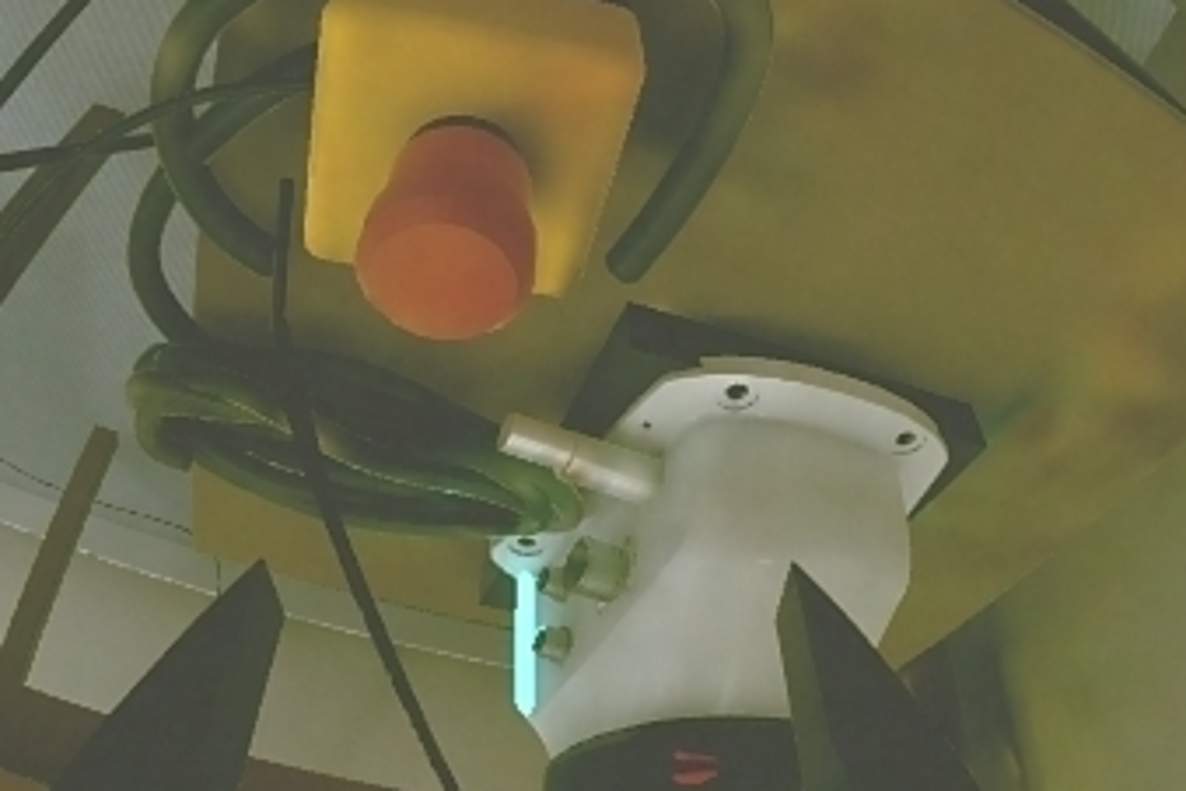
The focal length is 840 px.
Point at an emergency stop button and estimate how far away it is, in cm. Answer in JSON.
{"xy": [439, 169], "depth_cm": 16.1}
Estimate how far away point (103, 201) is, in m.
0.964
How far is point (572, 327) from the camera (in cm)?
31.9
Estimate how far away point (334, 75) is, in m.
0.176
